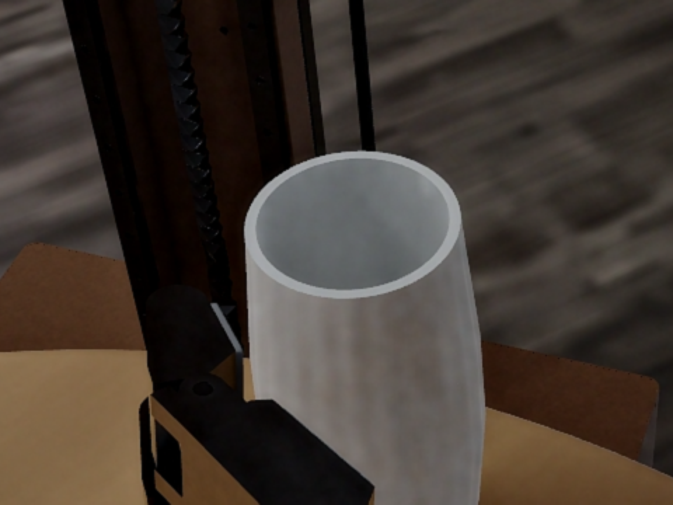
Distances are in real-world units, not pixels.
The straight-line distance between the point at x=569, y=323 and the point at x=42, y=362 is 1.08 m.
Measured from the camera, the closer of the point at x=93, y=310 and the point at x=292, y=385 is the point at x=292, y=385.
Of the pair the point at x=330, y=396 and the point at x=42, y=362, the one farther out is the point at x=42, y=362.
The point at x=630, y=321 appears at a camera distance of 1.73 m.
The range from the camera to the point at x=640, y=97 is 2.01 m.
